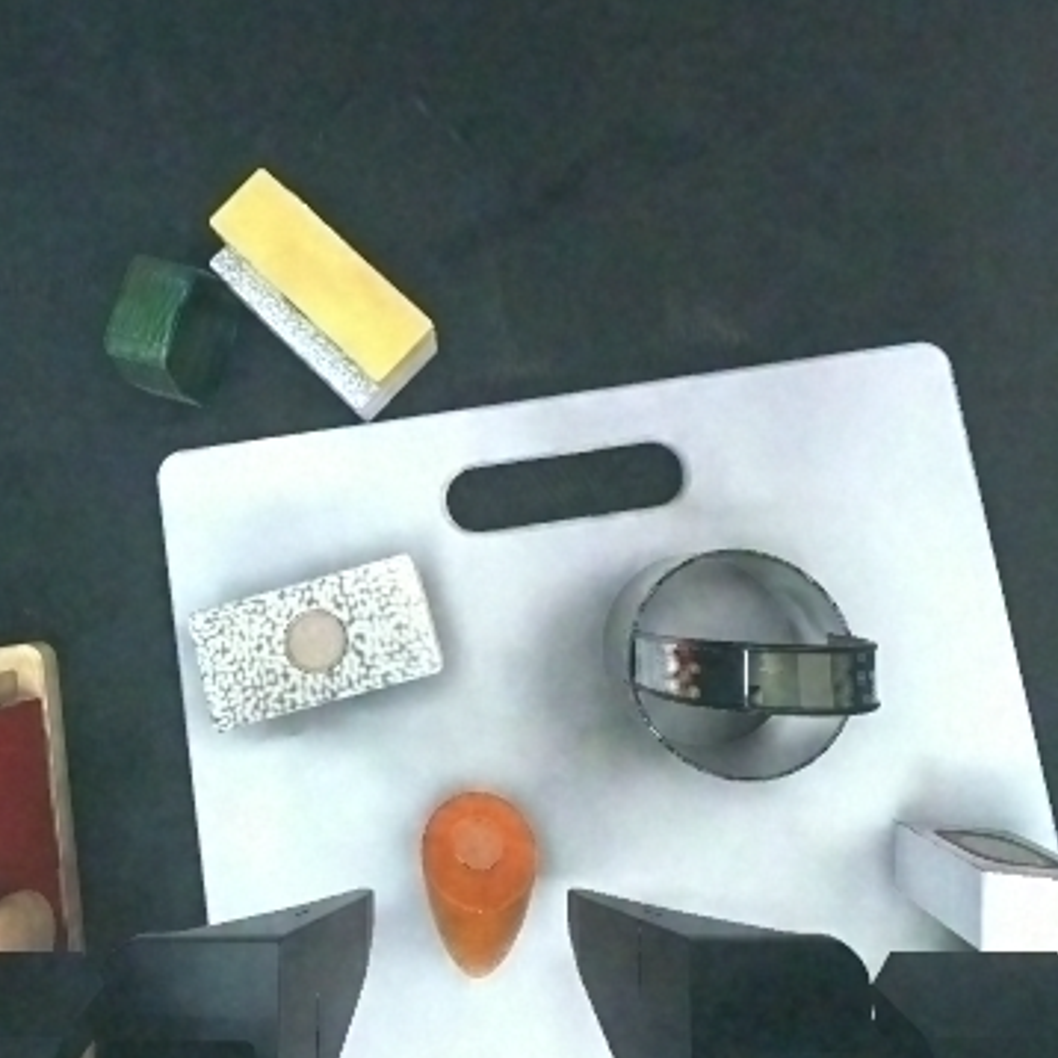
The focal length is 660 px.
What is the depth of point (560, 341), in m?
0.235
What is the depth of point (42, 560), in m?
0.230
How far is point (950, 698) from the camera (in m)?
0.216
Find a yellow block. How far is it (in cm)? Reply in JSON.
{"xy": [288, 240], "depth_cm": 20.5}
